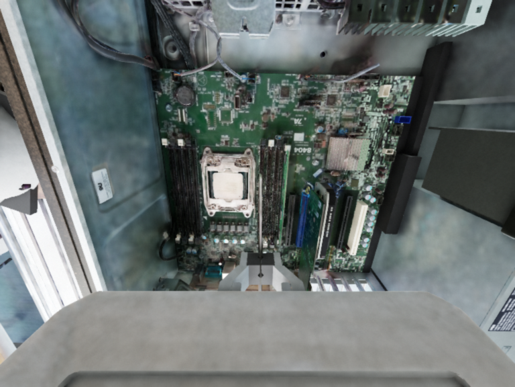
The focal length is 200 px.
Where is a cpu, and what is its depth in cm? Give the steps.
Position in the image: (235, 187)
Edges: (227, 168), (227, 201)
Apparent size = 201 - 168 = 33 px
Real size ≈ 4.9 cm
Distance = focal length × real size / apparent size = 200 × 4.9 / 33 = 29.7 cm
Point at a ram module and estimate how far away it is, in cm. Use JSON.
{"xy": [261, 191], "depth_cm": 13.8}
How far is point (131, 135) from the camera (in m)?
0.21
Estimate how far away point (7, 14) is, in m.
0.10
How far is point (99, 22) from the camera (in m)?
0.17
